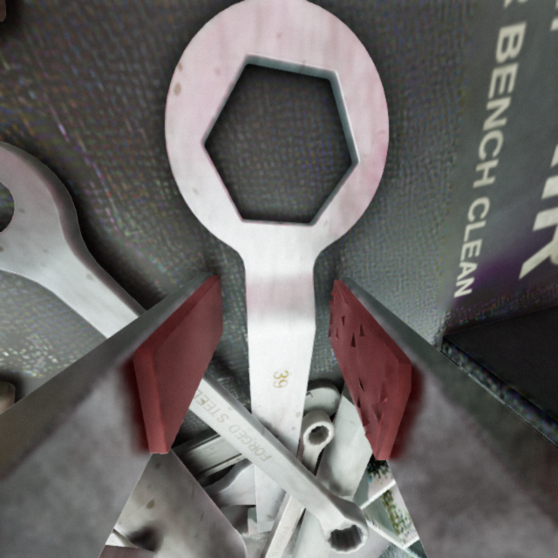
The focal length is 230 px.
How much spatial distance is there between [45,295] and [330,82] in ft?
0.344

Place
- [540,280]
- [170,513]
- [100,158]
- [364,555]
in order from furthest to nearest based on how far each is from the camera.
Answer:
[364,555]
[540,280]
[170,513]
[100,158]

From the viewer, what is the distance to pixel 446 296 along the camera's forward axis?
0.099 m

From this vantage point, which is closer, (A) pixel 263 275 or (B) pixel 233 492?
(A) pixel 263 275

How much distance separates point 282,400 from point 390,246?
0.232 ft

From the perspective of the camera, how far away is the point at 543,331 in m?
0.098

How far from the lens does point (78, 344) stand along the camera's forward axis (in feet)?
0.259

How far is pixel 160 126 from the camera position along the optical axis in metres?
0.059

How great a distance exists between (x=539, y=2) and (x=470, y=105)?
2.7cm

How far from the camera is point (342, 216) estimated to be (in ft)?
0.233

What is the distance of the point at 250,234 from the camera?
6.8 centimetres

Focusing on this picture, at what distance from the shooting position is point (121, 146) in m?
0.059

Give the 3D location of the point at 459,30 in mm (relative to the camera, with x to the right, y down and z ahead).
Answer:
(49, -68, 62)

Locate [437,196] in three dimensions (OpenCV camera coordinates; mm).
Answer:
(56, -29, 80)

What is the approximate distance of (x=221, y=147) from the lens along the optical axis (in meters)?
0.063

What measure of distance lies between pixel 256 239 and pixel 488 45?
0.086 m

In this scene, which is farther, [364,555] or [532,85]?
[364,555]

